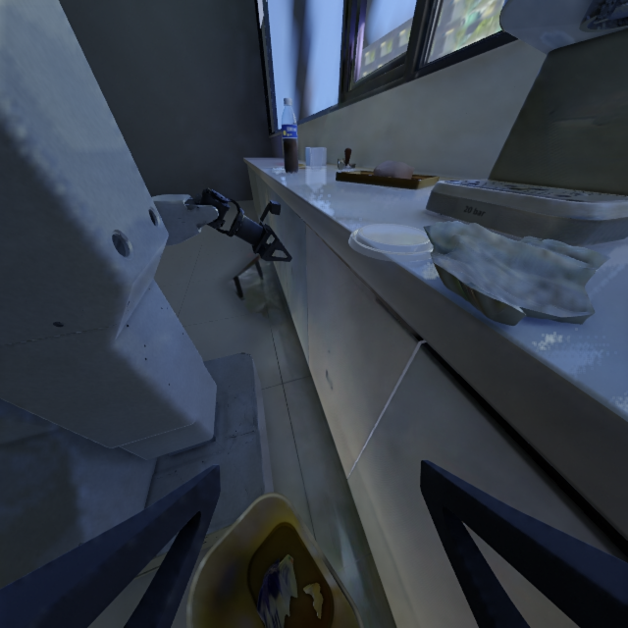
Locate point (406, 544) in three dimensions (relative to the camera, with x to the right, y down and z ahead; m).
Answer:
(0.143, 0.354, 0.296)

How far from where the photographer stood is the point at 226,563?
16.51 inches

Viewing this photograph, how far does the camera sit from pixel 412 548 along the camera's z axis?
11.05 inches

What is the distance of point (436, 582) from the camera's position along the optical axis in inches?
9.44

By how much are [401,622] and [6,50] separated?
0.915m

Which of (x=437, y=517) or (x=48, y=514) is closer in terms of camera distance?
(x=437, y=517)

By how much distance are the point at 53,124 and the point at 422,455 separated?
468 millimetres

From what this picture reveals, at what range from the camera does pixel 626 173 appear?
0.661 ft

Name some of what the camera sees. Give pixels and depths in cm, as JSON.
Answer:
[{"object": "clear plastic lid", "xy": [392, 245], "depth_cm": 17.2}, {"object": "drip tray", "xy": [518, 189], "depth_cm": 22.5}, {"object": "drink bottle", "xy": [289, 121], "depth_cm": 75.0}, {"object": "large crumpled sheet", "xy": [543, 282], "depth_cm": 11.7}]

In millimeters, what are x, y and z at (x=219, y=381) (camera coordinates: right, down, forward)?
(-346, 246, 704)

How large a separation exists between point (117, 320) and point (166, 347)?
0.511 ft

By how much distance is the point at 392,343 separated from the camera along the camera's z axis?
234mm

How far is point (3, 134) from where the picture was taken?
13.1 centimetres

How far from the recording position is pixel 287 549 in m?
0.558

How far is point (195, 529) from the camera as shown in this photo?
69mm

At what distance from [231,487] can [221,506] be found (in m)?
0.037

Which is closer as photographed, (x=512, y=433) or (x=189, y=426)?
(x=512, y=433)

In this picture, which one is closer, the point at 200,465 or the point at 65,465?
the point at 65,465
